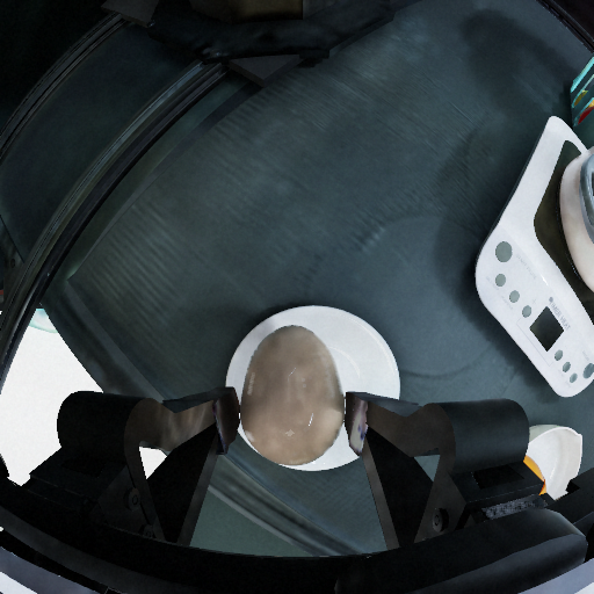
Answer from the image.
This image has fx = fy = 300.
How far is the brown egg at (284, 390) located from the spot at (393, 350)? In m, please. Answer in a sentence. distance from the brown egg at (284, 390) to the spot at (393, 350) is roughly 0.094 meters
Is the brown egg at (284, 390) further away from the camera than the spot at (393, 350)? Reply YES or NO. NO
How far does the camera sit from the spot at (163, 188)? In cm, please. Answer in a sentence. The range from the camera to the spot at (163, 188) is 17.5 centimeters.
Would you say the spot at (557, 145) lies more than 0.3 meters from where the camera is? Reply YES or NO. NO
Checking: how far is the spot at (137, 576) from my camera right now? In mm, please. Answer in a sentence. From where the picture was taken, the spot at (137, 576) is about 24 millimeters away.
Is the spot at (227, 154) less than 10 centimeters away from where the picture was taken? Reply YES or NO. NO
